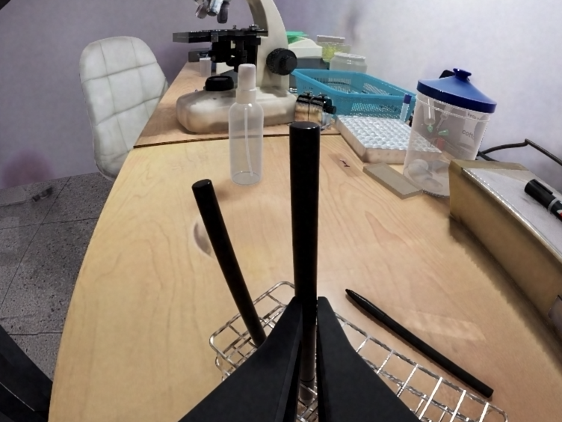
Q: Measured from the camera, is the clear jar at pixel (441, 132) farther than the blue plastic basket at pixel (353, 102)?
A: No.
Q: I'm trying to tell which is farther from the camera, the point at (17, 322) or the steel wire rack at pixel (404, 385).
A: The point at (17, 322).
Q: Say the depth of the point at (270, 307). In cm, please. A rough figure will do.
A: 24 centimetres.
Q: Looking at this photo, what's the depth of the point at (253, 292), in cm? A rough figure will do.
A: 25 centimetres.
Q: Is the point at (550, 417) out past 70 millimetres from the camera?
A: Yes.
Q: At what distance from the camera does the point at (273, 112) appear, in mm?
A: 559 millimetres.
